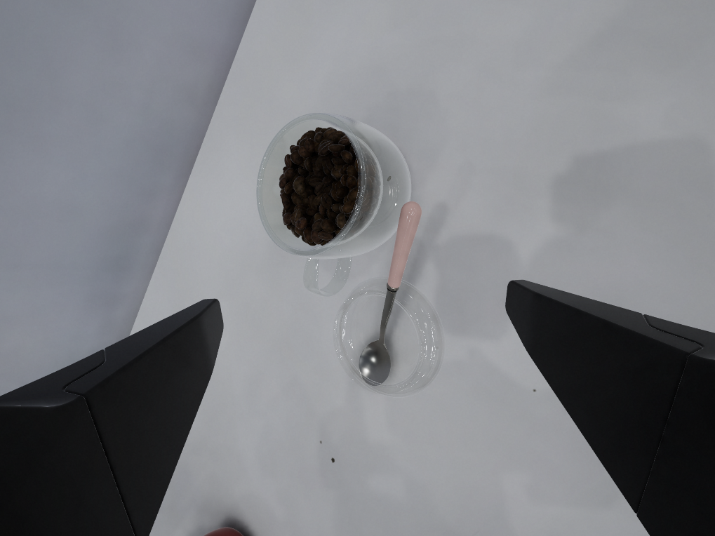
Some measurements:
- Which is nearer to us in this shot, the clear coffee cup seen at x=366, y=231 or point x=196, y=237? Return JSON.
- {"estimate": "clear coffee cup seen at x=366, y=231"}
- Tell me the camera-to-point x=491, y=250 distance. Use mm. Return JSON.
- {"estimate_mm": 240}
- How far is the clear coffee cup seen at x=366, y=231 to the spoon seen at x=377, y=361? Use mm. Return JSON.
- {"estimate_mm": 121}
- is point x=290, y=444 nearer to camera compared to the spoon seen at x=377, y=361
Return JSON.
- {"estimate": false}
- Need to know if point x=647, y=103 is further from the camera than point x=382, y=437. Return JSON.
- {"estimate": false}
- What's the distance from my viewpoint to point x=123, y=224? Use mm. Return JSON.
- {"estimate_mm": 425}
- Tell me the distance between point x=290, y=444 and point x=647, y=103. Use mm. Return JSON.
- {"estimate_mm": 373}
